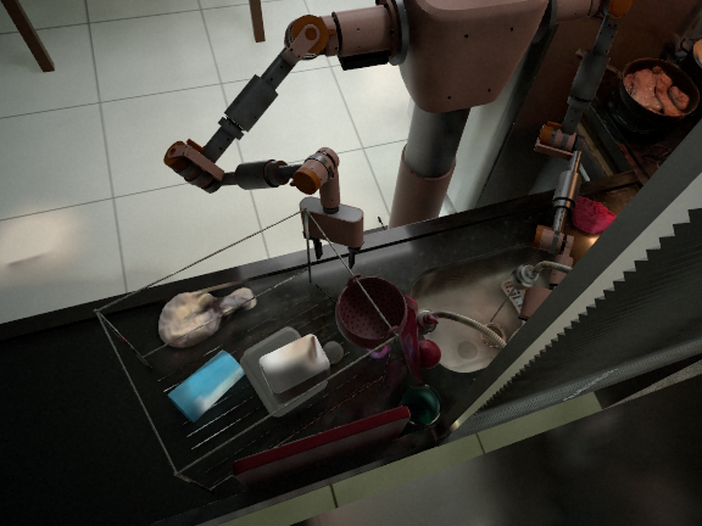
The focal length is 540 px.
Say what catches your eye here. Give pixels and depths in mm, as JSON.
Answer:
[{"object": "white tub", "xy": [304, 362], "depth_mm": 1139}, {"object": "blue cup", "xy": [218, 367], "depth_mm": 1195}, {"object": "frying pan", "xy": [635, 108], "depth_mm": 1581}]

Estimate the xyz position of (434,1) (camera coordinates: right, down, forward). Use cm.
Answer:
(17.3, -54.2, 110.8)

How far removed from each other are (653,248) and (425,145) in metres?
1.235

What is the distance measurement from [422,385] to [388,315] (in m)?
0.173

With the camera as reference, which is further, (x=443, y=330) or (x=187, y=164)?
(x=443, y=330)

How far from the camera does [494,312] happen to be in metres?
1.544

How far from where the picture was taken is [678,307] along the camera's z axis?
0.576 m

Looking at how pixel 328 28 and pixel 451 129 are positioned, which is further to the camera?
pixel 451 129

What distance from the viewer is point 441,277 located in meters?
1.490

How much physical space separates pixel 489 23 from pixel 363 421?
86.2 cm

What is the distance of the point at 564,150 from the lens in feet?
4.815

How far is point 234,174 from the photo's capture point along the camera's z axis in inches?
48.05

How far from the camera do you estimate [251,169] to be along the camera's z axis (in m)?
1.160

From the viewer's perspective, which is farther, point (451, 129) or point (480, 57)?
point (451, 129)

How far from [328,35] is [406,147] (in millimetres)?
599

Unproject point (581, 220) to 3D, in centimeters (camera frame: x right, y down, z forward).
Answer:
(65.7, -12.0, 148.7)

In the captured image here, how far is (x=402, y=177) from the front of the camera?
5.688ft

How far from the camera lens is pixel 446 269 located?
1464mm
